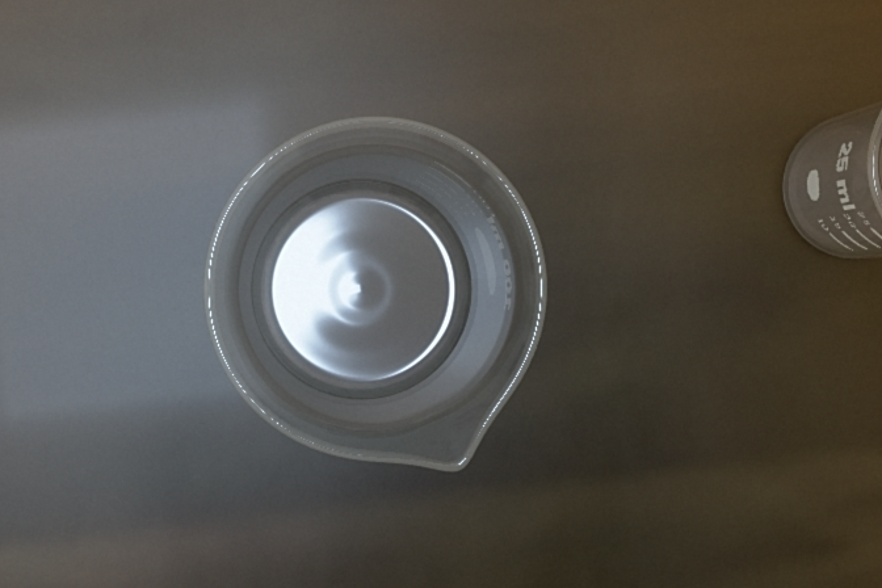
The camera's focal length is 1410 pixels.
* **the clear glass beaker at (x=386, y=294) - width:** 0.059 metres
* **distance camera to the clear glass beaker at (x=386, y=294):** 0.312 metres
